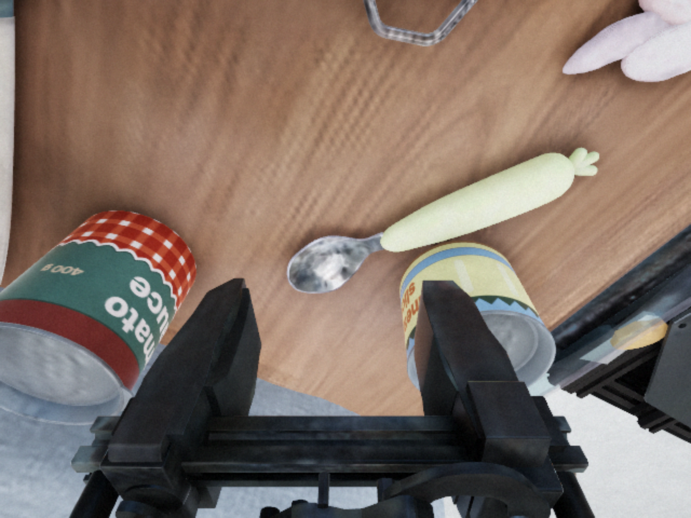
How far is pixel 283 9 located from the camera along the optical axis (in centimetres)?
14.1

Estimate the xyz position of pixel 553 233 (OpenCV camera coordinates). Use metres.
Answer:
(0.107, -0.013, 0.193)

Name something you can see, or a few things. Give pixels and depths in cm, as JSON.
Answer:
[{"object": "tomato sauce can", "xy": [86, 336], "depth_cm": 13.9}]

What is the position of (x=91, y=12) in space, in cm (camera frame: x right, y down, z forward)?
(-9.8, -9.5, 14.4)

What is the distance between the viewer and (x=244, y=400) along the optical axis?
9.7cm

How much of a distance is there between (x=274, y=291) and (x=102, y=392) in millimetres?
96

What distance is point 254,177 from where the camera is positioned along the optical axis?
0.596 feet

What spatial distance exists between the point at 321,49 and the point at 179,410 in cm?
13.7

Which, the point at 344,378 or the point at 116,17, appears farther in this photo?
the point at 344,378

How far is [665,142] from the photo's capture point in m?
0.164

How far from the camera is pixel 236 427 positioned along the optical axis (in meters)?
0.080

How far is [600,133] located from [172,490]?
0.644 ft

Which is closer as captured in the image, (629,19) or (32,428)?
(629,19)

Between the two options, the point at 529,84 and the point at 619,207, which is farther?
the point at 619,207

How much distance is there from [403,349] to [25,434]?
271 millimetres

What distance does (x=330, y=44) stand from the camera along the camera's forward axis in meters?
0.147

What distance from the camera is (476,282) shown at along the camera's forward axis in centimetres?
16.7

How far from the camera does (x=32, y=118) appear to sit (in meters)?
0.169
